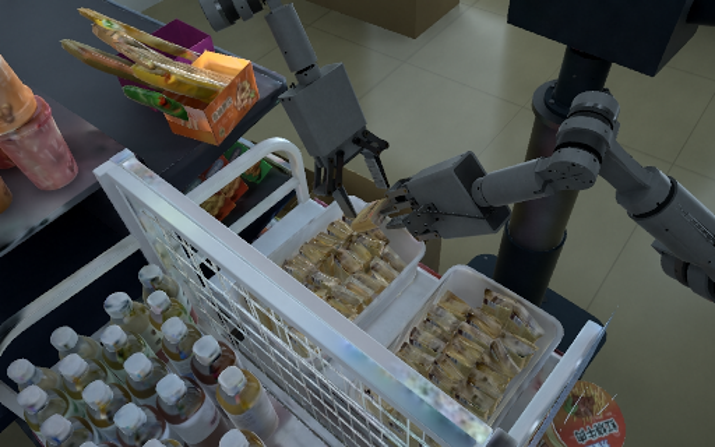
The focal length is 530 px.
Depth of the spot at pixel (397, 345) from the viewer? Measure in centimeters. A rough figure will do. Spell it out. Eighty-six centimetres.
distance camera the yellow drink bottle @ (238, 405)
Measure in centimeters. A rough figure will do. Spell it out. Seventy-two centimetres.
How much farther from the camera is the spot at pixel (549, 250) than the spot at pixel (577, 443)? Measure in centimeters. A rough figure will do. Spell it out. Fifty-one centimetres.
What depth does the camera see the reddish-brown drink bottle @ (200, 428) at? Measure in centimeters. A rough figure will do. Spell it out. Seventy-six centimetres.
Range to the spot at pixel (636, 30)? Measure in centimeters. A rough figure will do. Spell it out. Eighty-two centimetres.
For my depth test, please say which of the spot at pixel (171, 344) and the spot at pixel (342, 271) is the farther object. The spot at pixel (342, 271).
Please report the distance between the lens and the spot at pixel (324, 80). Measure in centimeters. A rough figure will do. Spell it out. Seventy-one centimetres.
